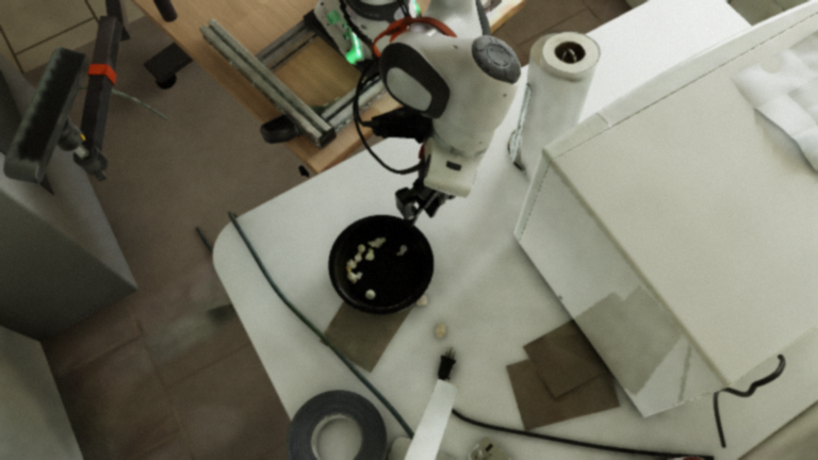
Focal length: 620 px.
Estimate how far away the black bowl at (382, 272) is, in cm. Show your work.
Real size ≈ 18.0 cm
Edge pixels: (328, 265), (433, 265)
Size in pixels = 433 − 328 = 105 px
Depth = focal length × real size ÷ size in pixels = 620 × 18.0 ÷ 105 = 106.3 cm
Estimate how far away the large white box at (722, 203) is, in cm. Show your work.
Real size ≈ 39.0 cm
Edge pixels: (642, 83), (808, 332)
Size in pixels = √((808 − 642)² + (332 − 83)²) = 299 px
Depth = focal length × real size ÷ size in pixels = 620 × 39.0 ÷ 299 = 80.9 cm
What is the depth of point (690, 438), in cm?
99.5
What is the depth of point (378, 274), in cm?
110.6
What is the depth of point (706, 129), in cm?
85.8
